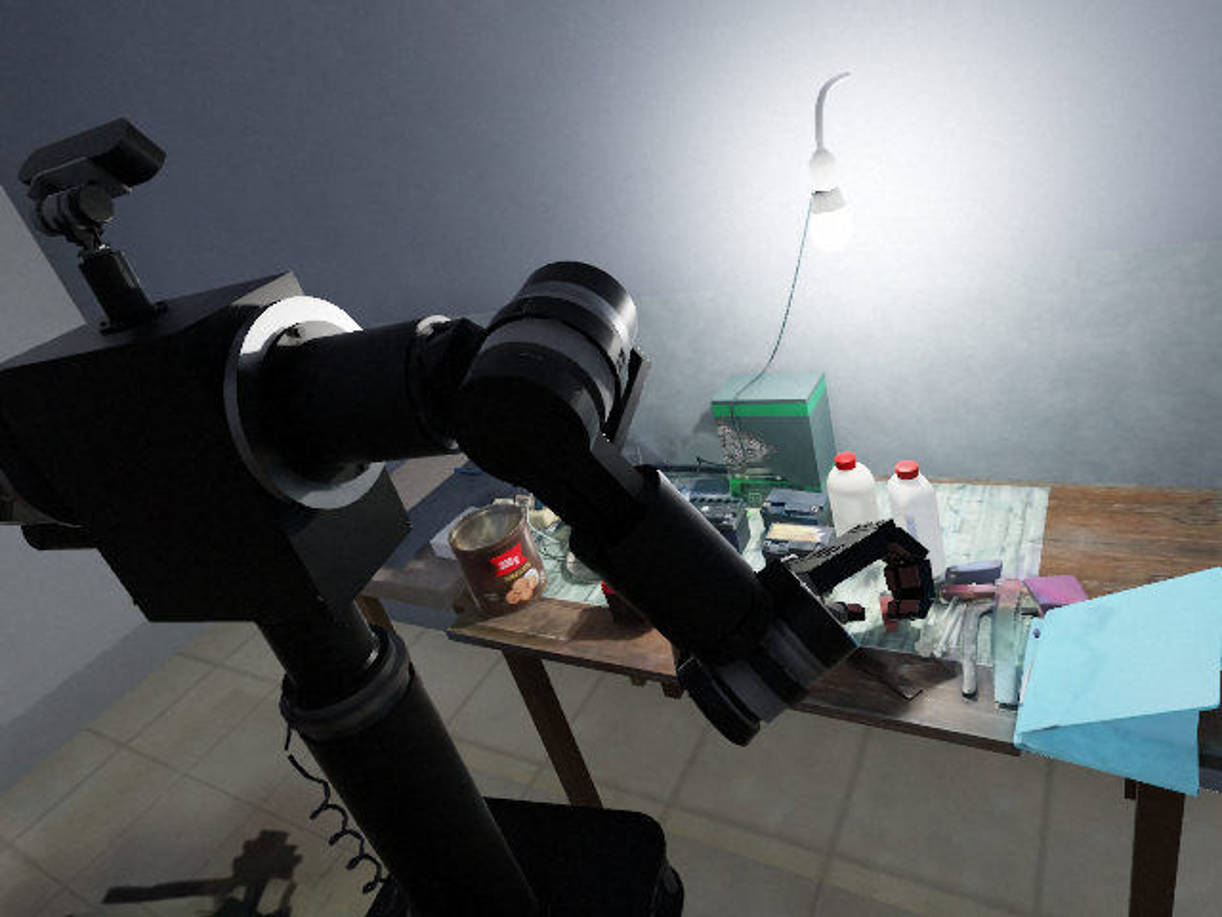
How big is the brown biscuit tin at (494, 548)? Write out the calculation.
Actual size: about 22.8 cm
Endpoints: (477, 508), (522, 611)
Size in pixels = sqrt((522 - 477)^2 + (611 - 508)^2) = 112 px
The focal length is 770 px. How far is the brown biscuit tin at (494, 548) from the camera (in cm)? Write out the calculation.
Depth = focal length * actual size / size in pixels = 770 * 22.8 / 112 = 156.8 cm
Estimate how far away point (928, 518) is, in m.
1.222
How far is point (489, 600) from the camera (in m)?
1.491
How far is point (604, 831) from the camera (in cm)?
143.1
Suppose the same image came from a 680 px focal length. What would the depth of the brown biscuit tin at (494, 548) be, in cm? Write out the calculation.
Depth = focal length * actual size / size in pixels = 680 * 22.8 / 112 = 138.4 cm
